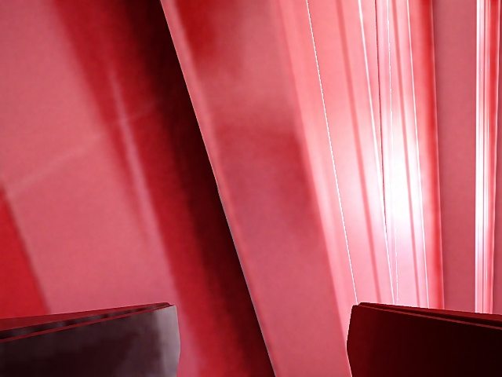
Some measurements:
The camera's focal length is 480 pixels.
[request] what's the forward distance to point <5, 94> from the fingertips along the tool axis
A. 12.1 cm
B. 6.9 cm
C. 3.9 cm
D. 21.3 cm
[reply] B
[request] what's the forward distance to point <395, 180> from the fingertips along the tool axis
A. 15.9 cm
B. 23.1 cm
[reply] B
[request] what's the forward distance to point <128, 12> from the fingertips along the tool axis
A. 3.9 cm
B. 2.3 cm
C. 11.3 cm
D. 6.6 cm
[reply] C
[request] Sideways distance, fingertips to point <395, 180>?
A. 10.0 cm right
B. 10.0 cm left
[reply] A
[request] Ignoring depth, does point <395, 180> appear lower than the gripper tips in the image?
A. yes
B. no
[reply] B
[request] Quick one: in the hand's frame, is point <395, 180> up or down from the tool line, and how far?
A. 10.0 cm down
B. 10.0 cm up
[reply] A
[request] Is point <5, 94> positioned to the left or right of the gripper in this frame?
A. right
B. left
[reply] B
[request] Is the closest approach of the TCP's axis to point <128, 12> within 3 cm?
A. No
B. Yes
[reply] A
